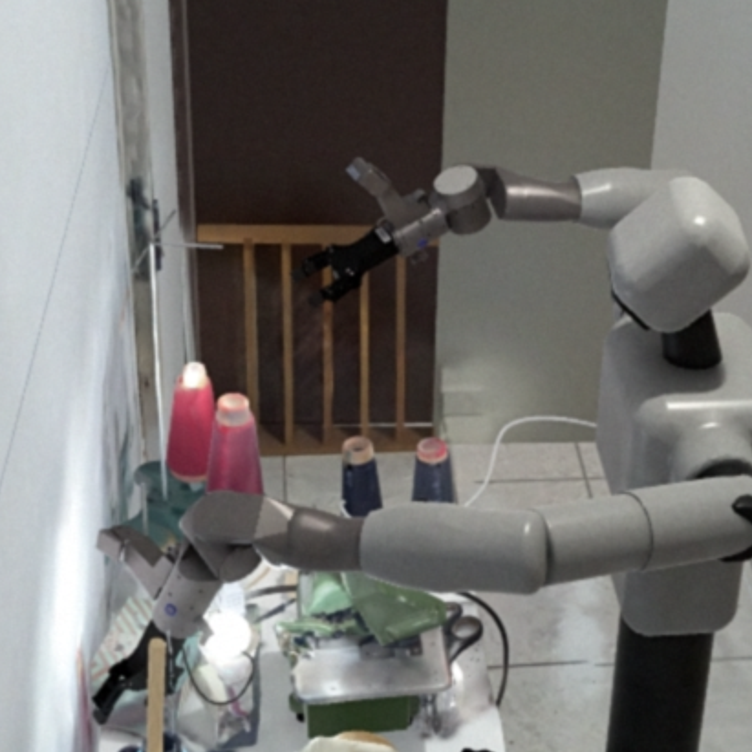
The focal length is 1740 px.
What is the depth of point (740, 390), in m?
2.078
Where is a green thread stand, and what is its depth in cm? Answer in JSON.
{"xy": [160, 498], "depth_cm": 246.7}
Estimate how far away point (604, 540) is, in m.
1.844
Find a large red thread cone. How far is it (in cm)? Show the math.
Position in the image: (229, 436)
Edge pixels: (210, 443), (257, 444)
Span in the image = sqrt((257 - 210)**2 + (444 - 443)**2) = 47 px
Physical span ~ 6.4 cm
Distance from the camera = focal length * physical span / span in the image = 1740 * 6.4 / 47 = 236.9 cm
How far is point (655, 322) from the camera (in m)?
2.043
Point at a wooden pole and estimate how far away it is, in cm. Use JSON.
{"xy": [156, 705], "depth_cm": 174.3}
